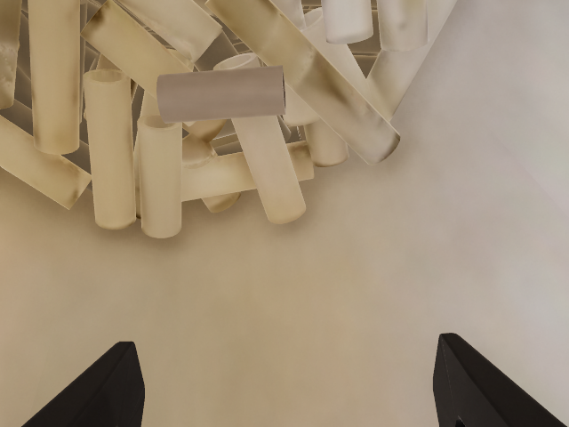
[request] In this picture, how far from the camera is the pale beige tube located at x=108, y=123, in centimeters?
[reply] About 21.6 cm from the camera.
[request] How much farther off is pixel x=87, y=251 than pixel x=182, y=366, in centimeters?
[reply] About 3.5 cm further away.
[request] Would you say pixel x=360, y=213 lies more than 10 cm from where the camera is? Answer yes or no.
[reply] yes
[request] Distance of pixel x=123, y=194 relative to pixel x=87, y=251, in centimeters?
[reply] About 2.8 cm.
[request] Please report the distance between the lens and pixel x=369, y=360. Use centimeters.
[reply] The camera is 18.4 cm from pixel x=369, y=360.
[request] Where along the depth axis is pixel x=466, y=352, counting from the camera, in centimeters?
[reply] About 9.4 cm.
